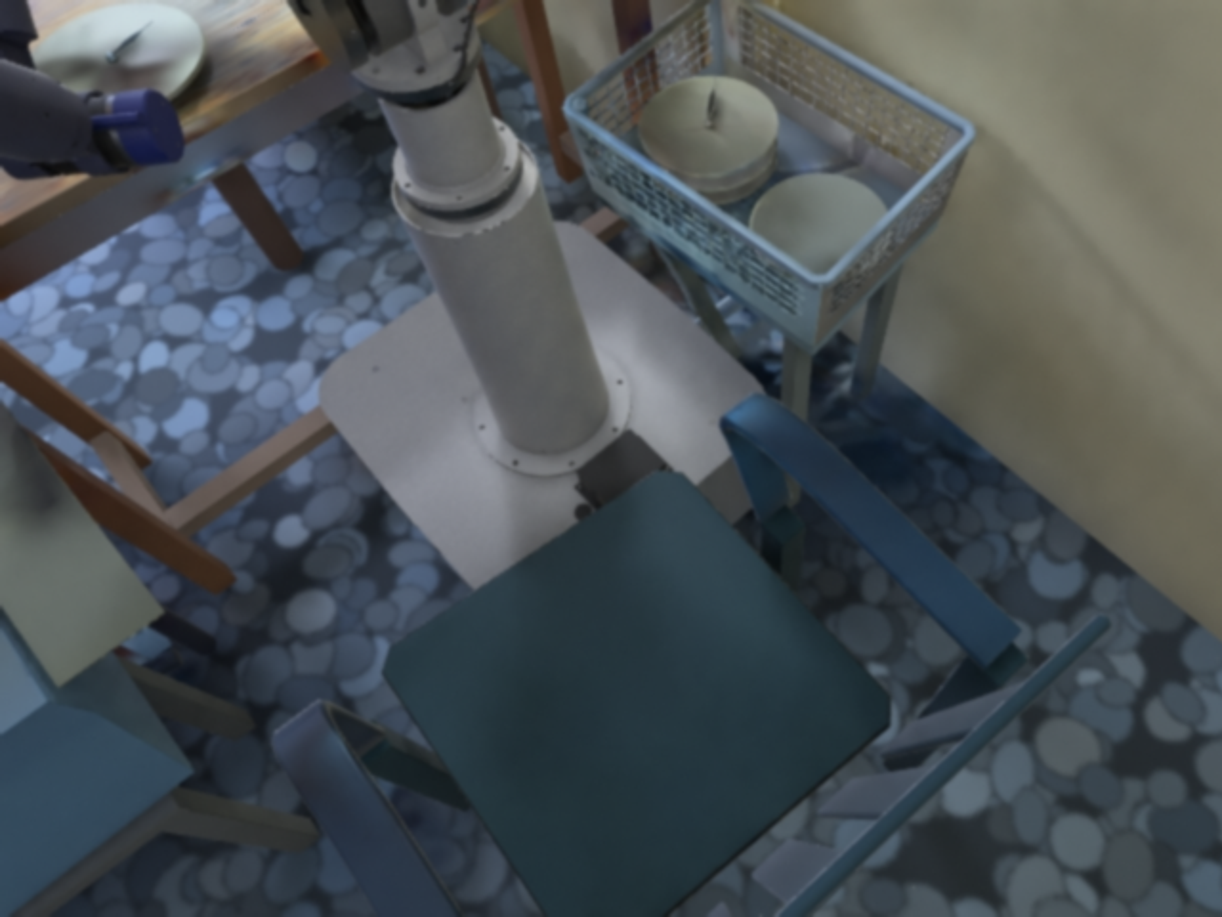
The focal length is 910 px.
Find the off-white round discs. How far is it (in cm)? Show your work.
Position in the image: (697, 144)
Edge pixels: (637, 127), (778, 127)
Size in pixels = 778 - 637 = 141 px
Actual size: about 20.8 cm
Depth = focal length * actual size / size in pixels = 910 * 20.8 / 141 = 134.2 cm
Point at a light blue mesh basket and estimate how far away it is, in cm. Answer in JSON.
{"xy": [905, 199], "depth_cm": 115.9}
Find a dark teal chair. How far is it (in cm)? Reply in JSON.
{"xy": [592, 780], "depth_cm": 105.9}
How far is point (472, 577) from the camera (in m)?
1.318
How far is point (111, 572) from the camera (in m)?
0.921
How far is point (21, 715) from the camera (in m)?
0.858
